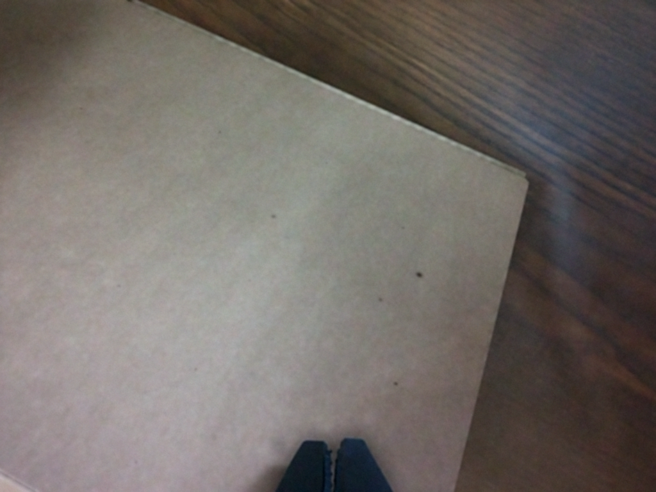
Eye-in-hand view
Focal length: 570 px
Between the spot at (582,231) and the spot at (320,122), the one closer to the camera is the spot at (320,122).
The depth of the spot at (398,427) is 11.0 centimeters.
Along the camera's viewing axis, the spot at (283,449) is 10.2 centimeters out.
